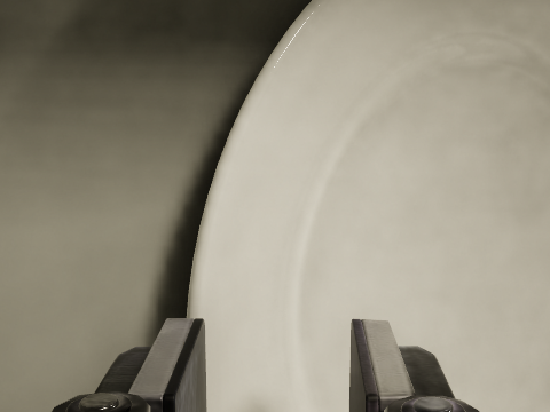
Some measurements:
What's the depth to pixel (509, 395)? No need to be exact. From where the picture was taken, pixel (509, 395) is about 24 cm away.
What distance is pixel (141, 30) from the camera at? No need to be exact. The distance from the camera to pixel (141, 30) comes out to 16 cm.
how far apart pixel (141, 277) and pixel (87, 28)
No need to be exact. Measured in 3D, the distance from pixel (141, 277) to pixel (87, 28) is 5 cm.
What distance is there between pixel (248, 150) and pixel (244, 319)? No need to be exact. The direct distance between pixel (248, 150) and pixel (244, 319) works out to 3 cm.
Can you tell if pixel (248, 150) is more than 11 cm away from the camera? yes
Could you work out the distance between pixel (141, 30) and pixel (509, 395)? No need to be exact. Pixel (141, 30) and pixel (509, 395) are 15 cm apart.
Need depth of pixel (31, 151) from the camera. No need to be exact. Pixel (31, 151) lies at roughly 15 cm from the camera.
Checking: how far is pixel (141, 277) from my camera right now? No need to be exact. Measured from the camera, pixel (141, 277) is 17 cm away.
